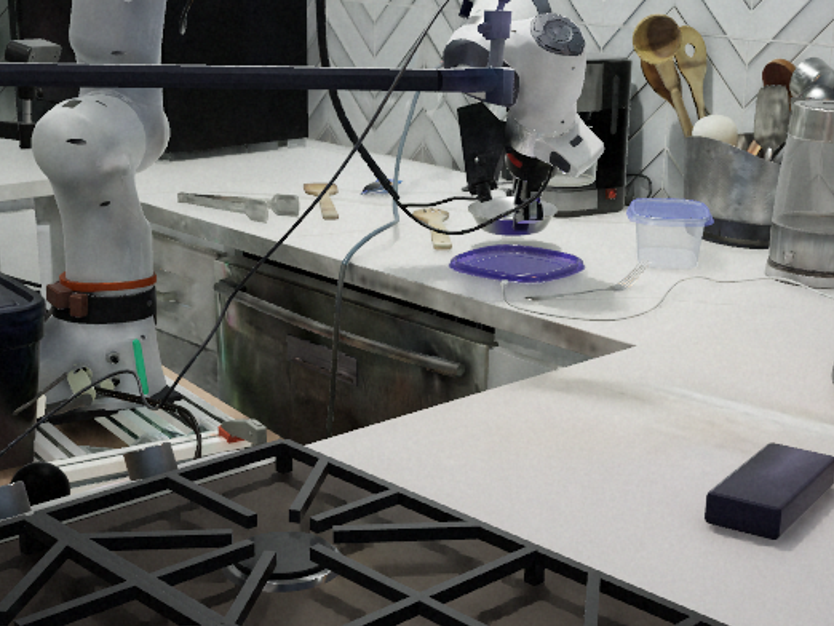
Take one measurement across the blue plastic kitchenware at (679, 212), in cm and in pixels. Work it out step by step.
Physical size ≈ 11.8 cm
Opposite edges: (626, 212), (709, 212)
Size in the image = 709 - 626 = 83 px
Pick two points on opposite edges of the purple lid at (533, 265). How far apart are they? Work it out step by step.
Physical size ≈ 17.9 cm
Opposite edges: (453, 256), (579, 271)
Size in the image = √((579 - 453)² + (271 - 256)²) = 127 px
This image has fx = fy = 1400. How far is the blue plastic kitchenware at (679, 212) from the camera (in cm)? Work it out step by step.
Distance = focal length × physical size / size in the image = 1400 × 11.8 / 83 = 199.0 cm
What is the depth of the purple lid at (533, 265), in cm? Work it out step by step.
Distance = focal length × physical size / size in the image = 1400 × 17.9 / 127 = 197.3 cm
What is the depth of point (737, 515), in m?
1.11
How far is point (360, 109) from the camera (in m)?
2.85
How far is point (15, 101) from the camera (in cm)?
306.1
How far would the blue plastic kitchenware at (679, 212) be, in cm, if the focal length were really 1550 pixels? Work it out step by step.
Distance = focal length × physical size / size in the image = 1550 × 11.8 / 83 = 220.4 cm
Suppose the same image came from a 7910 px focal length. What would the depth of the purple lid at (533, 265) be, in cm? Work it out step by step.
Distance = focal length × physical size / size in the image = 7910 × 17.9 / 127 = 1114.9 cm
